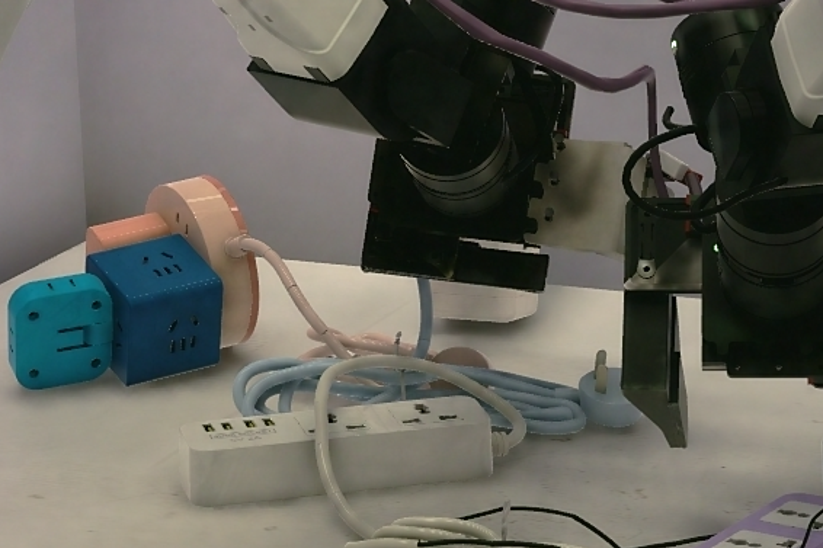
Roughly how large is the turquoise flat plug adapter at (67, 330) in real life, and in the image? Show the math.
Actual size ≈ 5.9 cm
Edge pixels: (8, 335), (113, 327)
Apparent size = √((113 - 8)² + (335 - 327)²) = 105 px
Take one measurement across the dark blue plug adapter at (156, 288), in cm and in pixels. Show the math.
Actual size ≈ 7.9 cm
Edge pixels: (145, 241), (178, 374)
Apparent size = √((178 - 145)² + (374 - 241)²) = 137 px
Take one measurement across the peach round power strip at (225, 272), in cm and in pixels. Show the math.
Actual size ≈ 9.6 cm
Edge pixels: (174, 181), (255, 325)
Apparent size = √((255 - 174)² + (325 - 181)²) = 165 px
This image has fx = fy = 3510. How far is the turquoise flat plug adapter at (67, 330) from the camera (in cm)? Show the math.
Depth = focal length × actual size / apparent size = 3510 × 5.9 / 105 = 197.2 cm
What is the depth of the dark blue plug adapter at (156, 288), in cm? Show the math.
Depth = focal length × actual size / apparent size = 3510 × 7.9 / 137 = 202.4 cm
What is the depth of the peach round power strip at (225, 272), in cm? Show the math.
Depth = focal length × actual size / apparent size = 3510 × 9.6 / 165 = 204.2 cm
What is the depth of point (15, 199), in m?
2.27
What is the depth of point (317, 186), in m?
2.28
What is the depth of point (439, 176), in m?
1.76
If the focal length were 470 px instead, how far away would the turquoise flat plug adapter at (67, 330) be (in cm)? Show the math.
Depth = focal length × actual size / apparent size = 470 × 5.9 / 105 = 26.4 cm
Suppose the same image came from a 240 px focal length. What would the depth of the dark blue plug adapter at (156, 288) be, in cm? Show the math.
Depth = focal length × actual size / apparent size = 240 × 7.9 / 137 = 13.8 cm
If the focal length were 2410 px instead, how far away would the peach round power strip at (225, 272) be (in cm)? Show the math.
Depth = focal length × actual size / apparent size = 2410 × 9.6 / 165 = 140.2 cm
